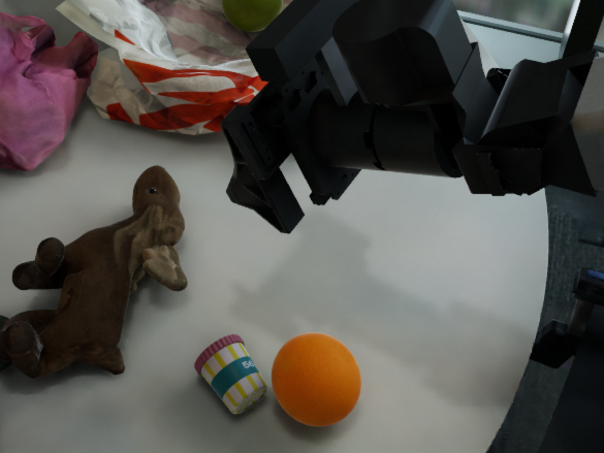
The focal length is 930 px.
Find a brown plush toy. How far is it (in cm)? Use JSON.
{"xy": [85, 269], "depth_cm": 75.8}
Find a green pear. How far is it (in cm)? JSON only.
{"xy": [245, 1], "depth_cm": 99.1}
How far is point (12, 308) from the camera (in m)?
0.80
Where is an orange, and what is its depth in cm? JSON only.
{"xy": [303, 366], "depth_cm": 69.9}
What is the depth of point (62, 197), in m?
0.88
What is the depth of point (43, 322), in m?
0.75
